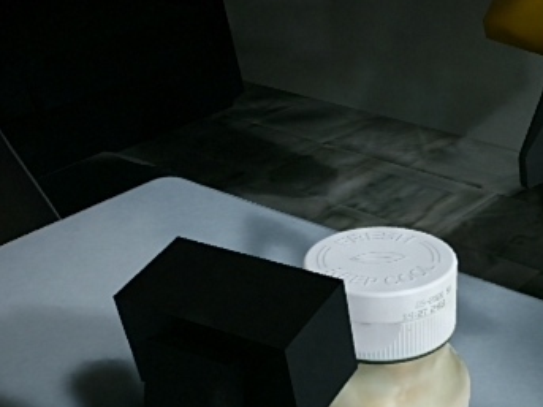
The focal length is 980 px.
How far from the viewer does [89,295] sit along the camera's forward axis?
2.382 ft

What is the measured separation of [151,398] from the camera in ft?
0.638

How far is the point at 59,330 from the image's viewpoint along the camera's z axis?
2.244 feet

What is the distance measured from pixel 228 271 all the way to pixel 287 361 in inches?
1.12

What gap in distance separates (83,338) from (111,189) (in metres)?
1.394

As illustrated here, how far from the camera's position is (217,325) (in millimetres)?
186

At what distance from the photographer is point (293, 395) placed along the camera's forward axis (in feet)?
0.599

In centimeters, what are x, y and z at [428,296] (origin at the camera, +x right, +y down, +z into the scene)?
(3.9, 2.3, 24.0)

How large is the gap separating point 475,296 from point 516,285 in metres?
1.512

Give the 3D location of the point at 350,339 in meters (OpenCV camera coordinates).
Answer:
(0.016, 0.028, 0.198)

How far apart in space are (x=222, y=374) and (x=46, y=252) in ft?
2.091

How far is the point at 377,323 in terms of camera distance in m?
0.240

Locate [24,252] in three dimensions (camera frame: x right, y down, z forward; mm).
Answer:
(-201, 40, 799)

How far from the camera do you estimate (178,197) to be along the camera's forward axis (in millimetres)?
877

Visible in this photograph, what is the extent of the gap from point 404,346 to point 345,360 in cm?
4.8

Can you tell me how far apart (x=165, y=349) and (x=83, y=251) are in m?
0.618

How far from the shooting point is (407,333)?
0.241 m

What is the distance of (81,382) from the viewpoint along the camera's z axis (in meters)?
0.623
